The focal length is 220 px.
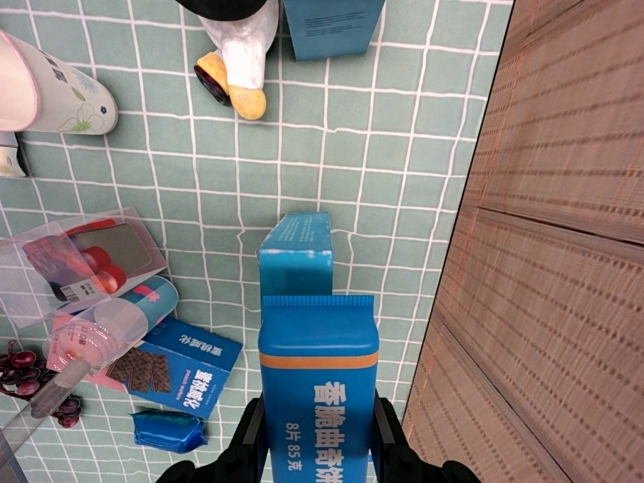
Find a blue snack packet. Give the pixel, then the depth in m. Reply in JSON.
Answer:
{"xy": [164, 438], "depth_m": 0.339}

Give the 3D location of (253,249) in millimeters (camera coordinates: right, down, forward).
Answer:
(-88, 10, 281)

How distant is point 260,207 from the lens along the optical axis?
265 mm

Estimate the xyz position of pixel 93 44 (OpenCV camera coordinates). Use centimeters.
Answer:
(-22.8, -19.6, 21.8)

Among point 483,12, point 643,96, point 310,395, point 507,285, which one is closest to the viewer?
point 310,395

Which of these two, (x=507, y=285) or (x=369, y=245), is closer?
(x=369, y=245)

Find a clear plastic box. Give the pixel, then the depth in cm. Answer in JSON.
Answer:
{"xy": [49, 272], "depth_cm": 20.2}

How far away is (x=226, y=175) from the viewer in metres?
0.25

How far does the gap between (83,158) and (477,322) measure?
1.01 metres

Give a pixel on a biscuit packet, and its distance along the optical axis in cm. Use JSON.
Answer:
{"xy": [329, 406], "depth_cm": 9.6}

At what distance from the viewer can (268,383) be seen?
0.09 m

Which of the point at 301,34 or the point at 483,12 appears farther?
the point at 483,12

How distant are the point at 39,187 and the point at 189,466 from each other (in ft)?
1.20

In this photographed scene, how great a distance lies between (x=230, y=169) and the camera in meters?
0.25

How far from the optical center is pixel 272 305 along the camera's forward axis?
101 mm

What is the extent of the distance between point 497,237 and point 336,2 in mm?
774

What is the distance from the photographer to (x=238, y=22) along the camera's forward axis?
5.96 inches

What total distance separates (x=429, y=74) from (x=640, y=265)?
0.51m

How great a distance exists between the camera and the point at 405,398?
355mm

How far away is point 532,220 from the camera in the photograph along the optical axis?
22.35 inches
